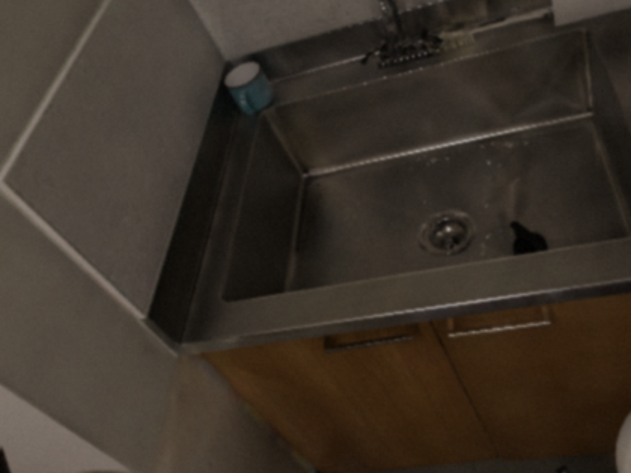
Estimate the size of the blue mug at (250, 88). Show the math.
Physical span ≈ 13.3 cm
Edges: (236, 65), (263, 108)
Apparent span = sqrt((263 - 236)^2 + (108 - 65)^2) = 51 px
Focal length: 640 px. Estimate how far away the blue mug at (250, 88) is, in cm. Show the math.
Distance from the camera = focal length * physical span / apparent span = 640 * 13.3 / 51 = 166.9 cm
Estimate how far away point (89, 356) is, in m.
0.973
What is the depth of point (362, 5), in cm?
149.7
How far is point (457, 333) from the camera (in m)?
1.076
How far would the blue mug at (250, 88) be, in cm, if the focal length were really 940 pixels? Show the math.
Distance from the camera = focal length * physical span / apparent span = 940 * 13.3 / 51 = 245.1 cm
